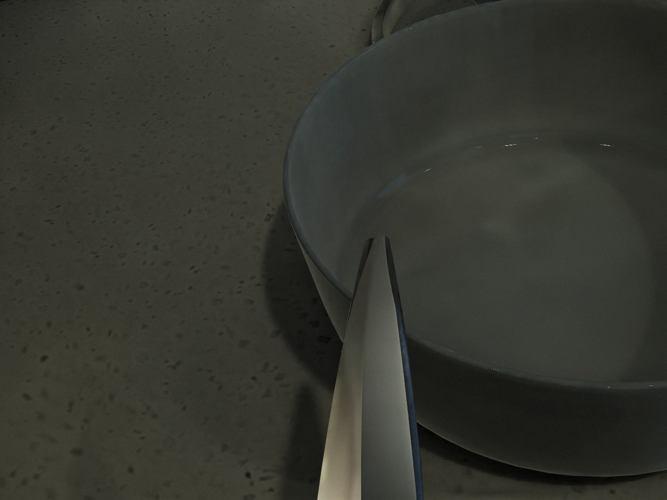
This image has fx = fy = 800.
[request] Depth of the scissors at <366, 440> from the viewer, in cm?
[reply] Approx. 15.1 cm
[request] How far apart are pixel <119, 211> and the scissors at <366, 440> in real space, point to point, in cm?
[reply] Approx. 22.8 cm
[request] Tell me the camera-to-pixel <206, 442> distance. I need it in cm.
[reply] Approx. 26.2 cm
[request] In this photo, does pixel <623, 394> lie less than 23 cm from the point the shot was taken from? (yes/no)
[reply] Yes
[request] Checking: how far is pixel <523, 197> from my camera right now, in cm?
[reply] Approx. 31.3 cm
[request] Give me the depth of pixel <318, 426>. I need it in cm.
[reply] Approx. 26.1 cm
